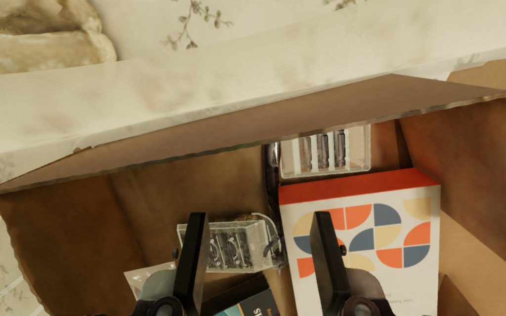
The clear razor cartridge pack at x=244, y=236 is located 11.3 cm from the end effector's fingertips.
The TCP must translate sideways to align with the spot at x=479, y=199, by 12.2 cm to the right.
Along the gripper's pointing direction, the spot at x=450, y=228 lies ahead of the fingertips by 6.2 cm.
The spot at x=454, y=87 lies roughly 11.5 cm from the fingertips.
Laterally, the spot at x=450, y=228 lies away from the gripper tips by 16.8 cm to the right.
